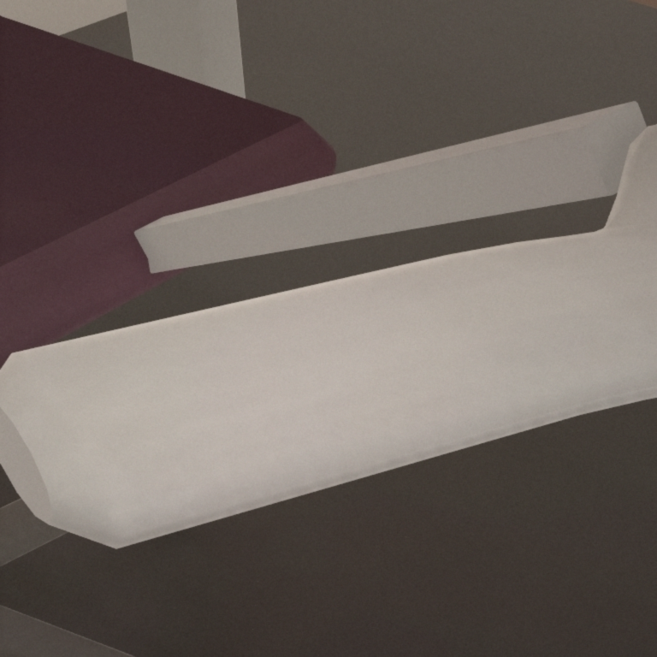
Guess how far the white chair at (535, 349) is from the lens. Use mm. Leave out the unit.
395

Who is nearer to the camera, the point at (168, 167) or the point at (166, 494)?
point at (166, 494)

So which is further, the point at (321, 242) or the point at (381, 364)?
point at (321, 242)

